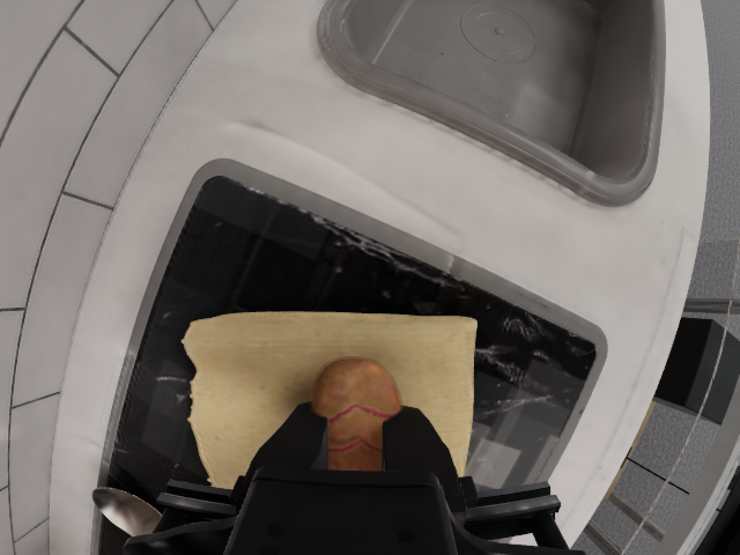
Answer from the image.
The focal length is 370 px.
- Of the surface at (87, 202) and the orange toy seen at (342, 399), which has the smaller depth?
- The orange toy seen at (342, 399)
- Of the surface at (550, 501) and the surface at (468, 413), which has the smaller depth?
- The surface at (550, 501)
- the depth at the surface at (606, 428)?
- 14.3 centimetres
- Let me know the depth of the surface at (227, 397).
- 13.0 centimetres
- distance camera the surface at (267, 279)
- 13.8 centimetres
